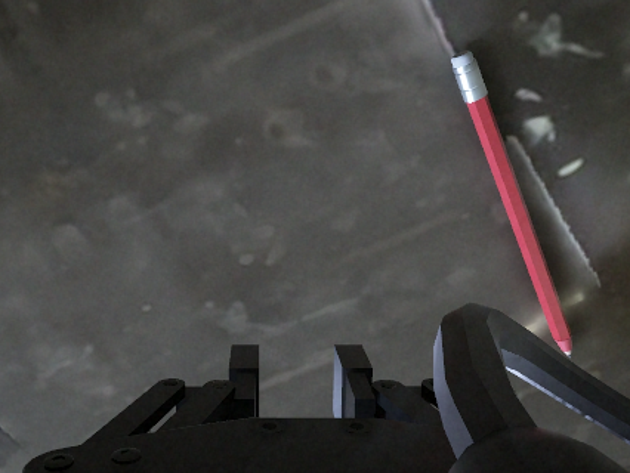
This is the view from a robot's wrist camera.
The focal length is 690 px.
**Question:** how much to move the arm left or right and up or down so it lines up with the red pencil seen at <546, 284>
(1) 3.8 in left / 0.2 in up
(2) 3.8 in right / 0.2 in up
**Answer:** 2

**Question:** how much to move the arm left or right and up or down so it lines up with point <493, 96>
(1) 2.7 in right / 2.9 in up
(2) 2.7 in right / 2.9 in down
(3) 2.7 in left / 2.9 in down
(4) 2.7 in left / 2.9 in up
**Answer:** 1

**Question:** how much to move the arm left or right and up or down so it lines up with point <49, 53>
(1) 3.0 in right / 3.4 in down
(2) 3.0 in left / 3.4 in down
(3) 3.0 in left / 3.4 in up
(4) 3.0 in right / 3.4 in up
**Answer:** 3

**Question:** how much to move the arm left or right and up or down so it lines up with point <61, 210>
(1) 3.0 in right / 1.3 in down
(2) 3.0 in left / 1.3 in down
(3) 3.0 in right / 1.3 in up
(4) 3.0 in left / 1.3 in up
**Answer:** 4

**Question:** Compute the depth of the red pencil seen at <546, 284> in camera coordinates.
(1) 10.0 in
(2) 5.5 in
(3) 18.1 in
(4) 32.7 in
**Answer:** 1

